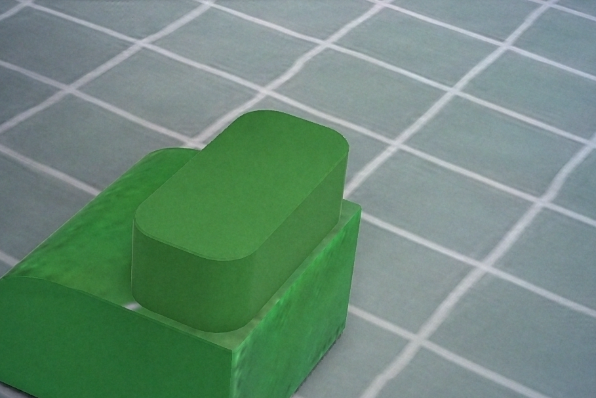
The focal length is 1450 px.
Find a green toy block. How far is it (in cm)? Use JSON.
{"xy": [179, 299], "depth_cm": 29.9}
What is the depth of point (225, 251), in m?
0.292
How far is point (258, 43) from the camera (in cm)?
48.5
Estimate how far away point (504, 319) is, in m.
0.375
